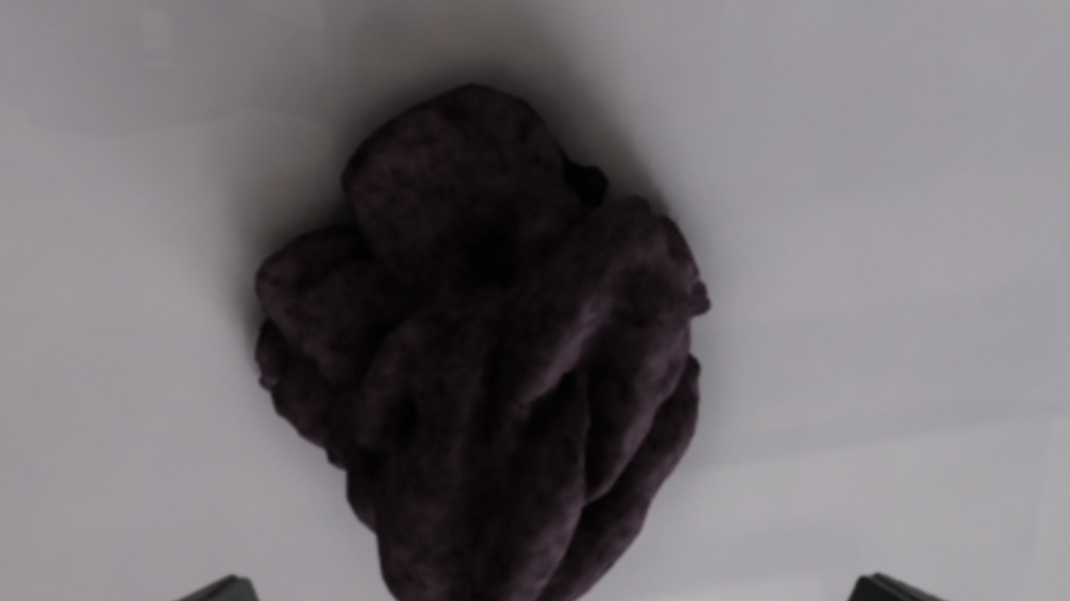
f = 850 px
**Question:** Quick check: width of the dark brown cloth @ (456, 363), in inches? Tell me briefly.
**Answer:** The dark brown cloth @ (456, 363) is roughly 3.2 inches across.

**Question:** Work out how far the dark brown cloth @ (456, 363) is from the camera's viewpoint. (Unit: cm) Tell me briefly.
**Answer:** Looking through the camera, the dark brown cloth @ (456, 363) is about 14.2 centimeters away.

